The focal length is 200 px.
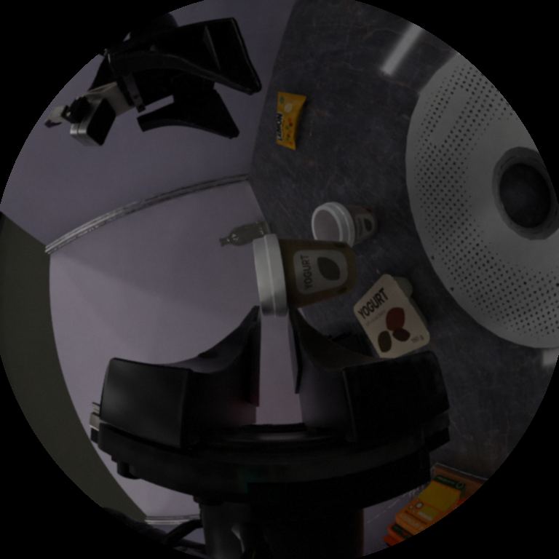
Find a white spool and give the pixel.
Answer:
(464, 235)

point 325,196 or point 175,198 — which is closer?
point 325,196

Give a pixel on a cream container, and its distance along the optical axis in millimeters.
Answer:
(392,306), 210 millimeters

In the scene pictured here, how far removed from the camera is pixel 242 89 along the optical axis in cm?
9.3

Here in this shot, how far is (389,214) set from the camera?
220 mm

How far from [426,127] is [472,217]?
0.073 metres

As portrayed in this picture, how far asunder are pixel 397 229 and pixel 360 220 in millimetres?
51

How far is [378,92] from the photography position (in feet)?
0.470

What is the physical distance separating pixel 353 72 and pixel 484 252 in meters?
0.273

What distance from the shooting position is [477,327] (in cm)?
13.7

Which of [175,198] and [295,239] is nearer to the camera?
[295,239]

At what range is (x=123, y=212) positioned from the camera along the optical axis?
0.544 meters

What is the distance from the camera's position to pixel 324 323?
487 millimetres

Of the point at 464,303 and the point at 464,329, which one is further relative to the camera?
the point at 464,329

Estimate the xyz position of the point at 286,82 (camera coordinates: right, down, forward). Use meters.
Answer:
(0.014, -0.409, 0.270)

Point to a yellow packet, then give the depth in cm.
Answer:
(287, 126), 30.3 cm

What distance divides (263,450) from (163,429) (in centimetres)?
1.7

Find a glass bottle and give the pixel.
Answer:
(239, 234)

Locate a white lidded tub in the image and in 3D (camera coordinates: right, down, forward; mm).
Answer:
(362, 219), at (102, -74, 224)

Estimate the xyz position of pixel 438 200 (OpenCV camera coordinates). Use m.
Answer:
(0.117, -0.058, 0.105)

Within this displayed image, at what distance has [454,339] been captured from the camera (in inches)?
6.62

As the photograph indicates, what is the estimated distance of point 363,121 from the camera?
188 millimetres

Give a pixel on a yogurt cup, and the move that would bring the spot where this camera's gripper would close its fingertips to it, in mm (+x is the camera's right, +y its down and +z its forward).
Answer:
(322, 268), offset (34, -23, 2)
